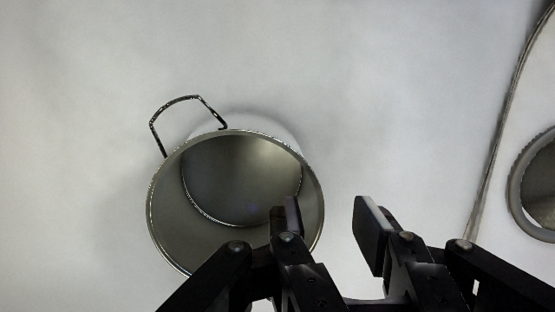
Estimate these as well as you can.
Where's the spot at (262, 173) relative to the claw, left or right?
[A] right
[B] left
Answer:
B
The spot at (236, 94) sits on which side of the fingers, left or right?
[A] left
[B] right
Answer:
A
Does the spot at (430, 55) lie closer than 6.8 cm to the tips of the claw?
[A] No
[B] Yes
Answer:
A
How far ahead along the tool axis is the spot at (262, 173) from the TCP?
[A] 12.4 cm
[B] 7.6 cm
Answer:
B
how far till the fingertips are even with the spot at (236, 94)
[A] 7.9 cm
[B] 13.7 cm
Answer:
A
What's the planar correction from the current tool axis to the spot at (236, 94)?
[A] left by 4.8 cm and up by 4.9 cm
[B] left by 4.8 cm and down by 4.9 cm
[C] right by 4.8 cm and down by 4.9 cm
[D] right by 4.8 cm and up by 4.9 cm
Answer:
A
